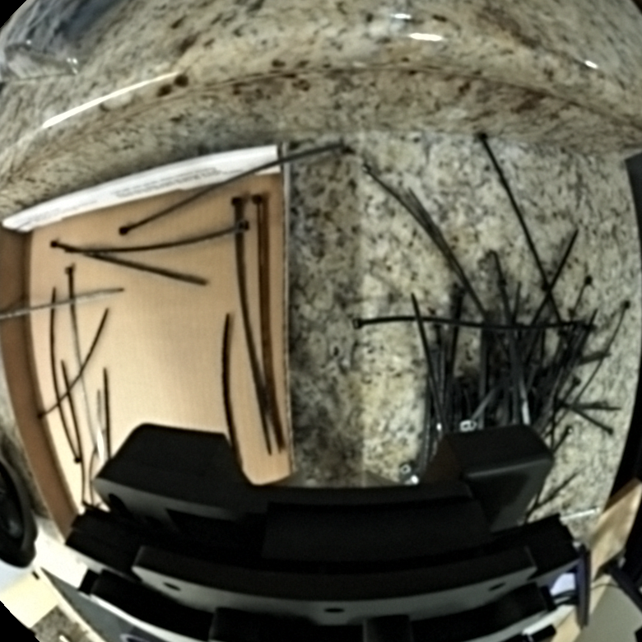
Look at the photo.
**does the gripper need to shift left to line up with pixel (483, 165)**
no

**does pixel (371, 14) fall within 9.2cm of gripper tips**
no

**What's the forward offset of pixel (483, 165) from the fingertips along the tool axis? A rough figure will do.**
13cm

